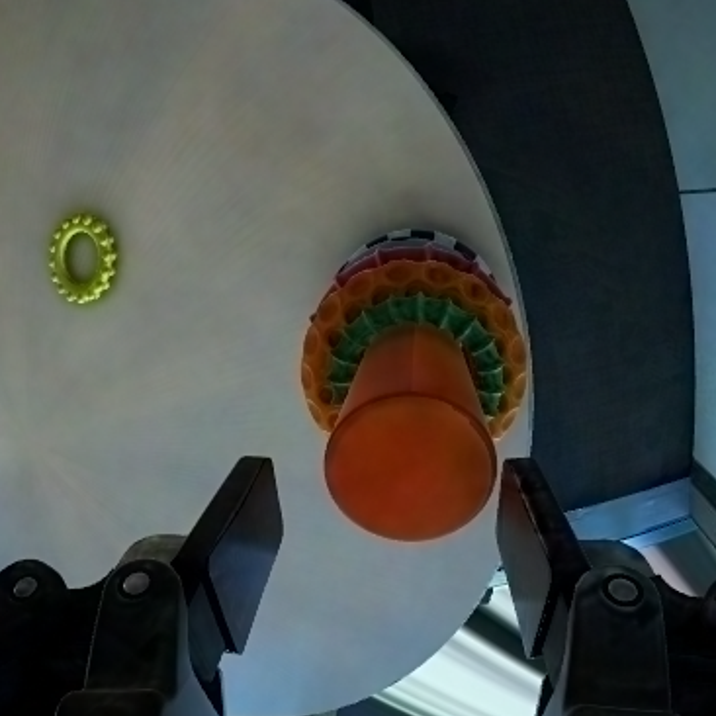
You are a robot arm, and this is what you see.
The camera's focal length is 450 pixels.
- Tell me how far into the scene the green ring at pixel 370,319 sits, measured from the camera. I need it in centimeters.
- 14.9 cm
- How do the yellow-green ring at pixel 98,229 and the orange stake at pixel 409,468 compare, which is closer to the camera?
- the orange stake
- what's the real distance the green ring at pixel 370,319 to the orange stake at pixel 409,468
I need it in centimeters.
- 6.5 cm
